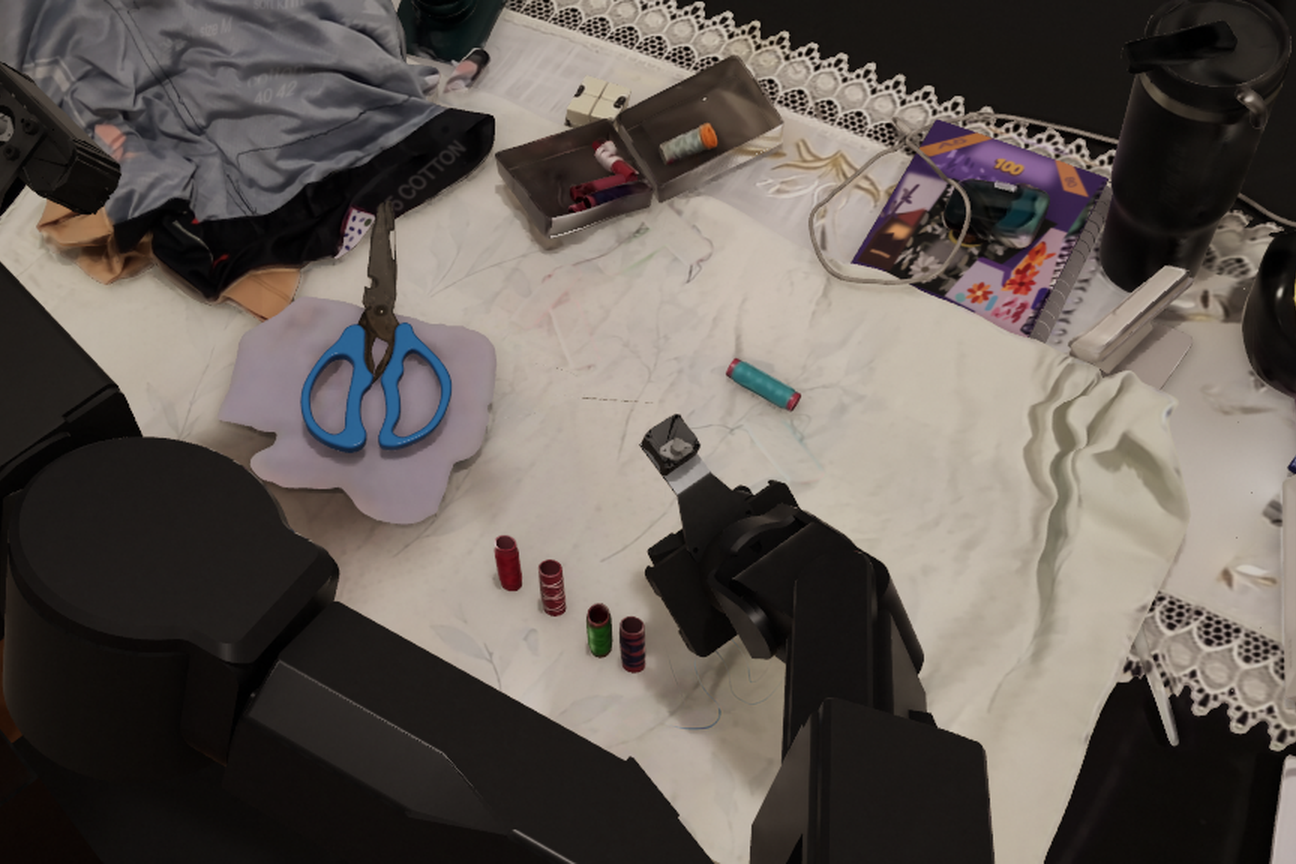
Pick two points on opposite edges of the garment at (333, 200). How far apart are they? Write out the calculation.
True span ~ 27.9 cm
Edge pixels: (156, 265), (493, 142)
Span in the image = sqrt((493 - 156)**2 + (265 - 142)**2) = 359 px
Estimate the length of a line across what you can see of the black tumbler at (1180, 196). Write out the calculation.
True span ~ 8.4 cm
Edge pixels: (1111, 174), (1226, 212)
Span in the image = sqrt((1226 - 1111)**2 + (212 - 174)**2) = 121 px
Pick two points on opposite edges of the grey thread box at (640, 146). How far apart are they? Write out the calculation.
True span ~ 8.2 cm
Edge pixels: (625, 109), (663, 202)
Span in the image = sqrt((663 - 625)**2 + (202 - 109)**2) = 100 px
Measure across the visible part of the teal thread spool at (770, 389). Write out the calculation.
True span ~ 5.7 cm
Edge pixels: (729, 366), (797, 404)
Span in the image = sqrt((797 - 729)**2 + (404 - 366)**2) = 78 px
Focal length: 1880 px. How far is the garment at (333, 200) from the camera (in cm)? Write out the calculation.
Depth = focal length * true span / span in the image = 1880 * 27.9 / 359 = 146.1 cm
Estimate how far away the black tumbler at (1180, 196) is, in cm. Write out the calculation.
Depth = focal length * true span / span in the image = 1880 * 8.4 / 121 = 130.5 cm
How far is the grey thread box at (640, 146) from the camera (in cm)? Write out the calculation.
Depth = focal length * true span / span in the image = 1880 * 8.2 / 100 = 154.2 cm
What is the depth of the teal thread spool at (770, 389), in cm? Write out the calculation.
Depth = focal length * true span / span in the image = 1880 * 5.7 / 78 = 137.4 cm
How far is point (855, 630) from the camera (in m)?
0.95
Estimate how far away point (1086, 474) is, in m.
1.28
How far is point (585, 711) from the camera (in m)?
1.24
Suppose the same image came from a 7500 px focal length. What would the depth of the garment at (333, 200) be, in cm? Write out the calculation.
Depth = focal length * true span / span in the image = 7500 * 27.9 / 359 = 582.9 cm
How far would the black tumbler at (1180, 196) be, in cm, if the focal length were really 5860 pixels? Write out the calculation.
Depth = focal length * true span / span in the image = 5860 * 8.4 / 121 = 406.8 cm
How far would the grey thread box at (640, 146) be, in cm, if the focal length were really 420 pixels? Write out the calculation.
Depth = focal length * true span / span in the image = 420 * 8.2 / 100 = 34.4 cm
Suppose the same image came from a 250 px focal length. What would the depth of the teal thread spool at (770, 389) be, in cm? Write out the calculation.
Depth = focal length * true span / span in the image = 250 * 5.7 / 78 = 18.3 cm
